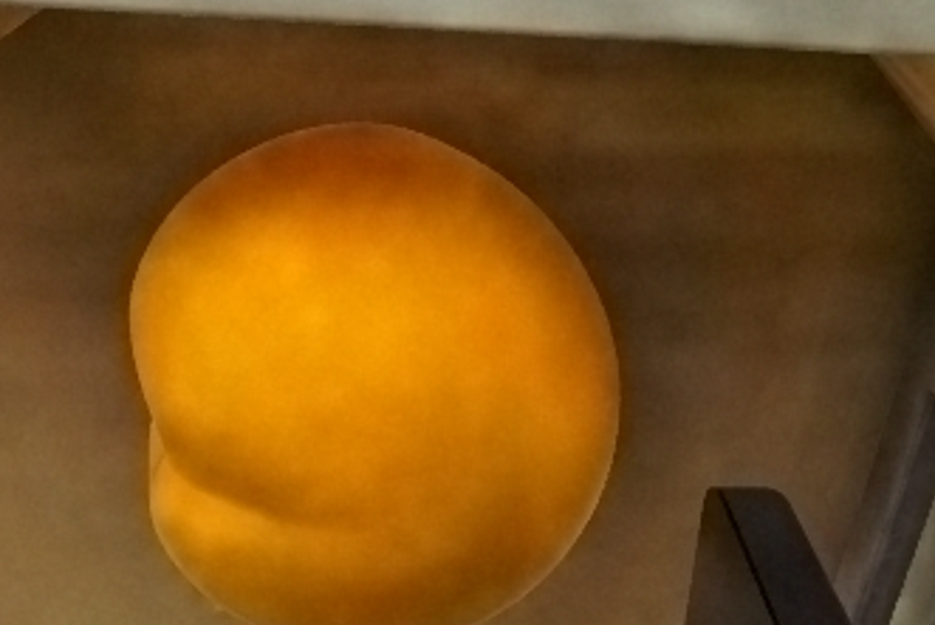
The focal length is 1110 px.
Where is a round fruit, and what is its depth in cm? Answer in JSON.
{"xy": [374, 465], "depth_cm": 10.7}
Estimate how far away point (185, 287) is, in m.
0.11
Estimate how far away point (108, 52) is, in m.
0.14
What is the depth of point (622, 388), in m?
0.17
